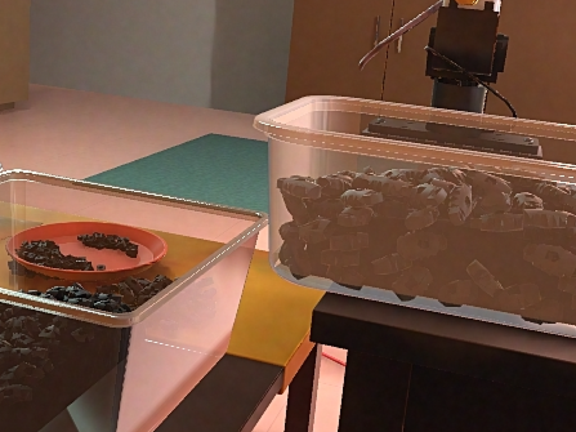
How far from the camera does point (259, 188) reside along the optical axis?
249.0 cm

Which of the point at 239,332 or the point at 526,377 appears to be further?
the point at 239,332

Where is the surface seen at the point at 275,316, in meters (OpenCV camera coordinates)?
(-0.014, 0.107, 0.838)

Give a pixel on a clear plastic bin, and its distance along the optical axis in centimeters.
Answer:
(517, 204), 37.3 centimeters

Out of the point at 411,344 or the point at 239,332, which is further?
the point at 239,332

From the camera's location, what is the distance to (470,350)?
1.249ft

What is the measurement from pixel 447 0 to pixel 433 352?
0.588 metres

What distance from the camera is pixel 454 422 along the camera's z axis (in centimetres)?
41.5

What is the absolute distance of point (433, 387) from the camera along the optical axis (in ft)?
1.358

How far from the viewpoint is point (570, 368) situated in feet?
1.211

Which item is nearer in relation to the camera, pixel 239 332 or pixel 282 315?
pixel 239 332

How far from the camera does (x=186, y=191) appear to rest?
2.372 metres

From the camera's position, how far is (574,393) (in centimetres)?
37.1

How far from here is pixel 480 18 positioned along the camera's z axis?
86.3 centimetres

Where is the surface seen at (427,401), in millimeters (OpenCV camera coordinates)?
(73, 98, 417)

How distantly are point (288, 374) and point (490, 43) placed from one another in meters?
0.425

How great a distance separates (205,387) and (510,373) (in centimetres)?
35.8

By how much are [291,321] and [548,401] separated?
0.450m
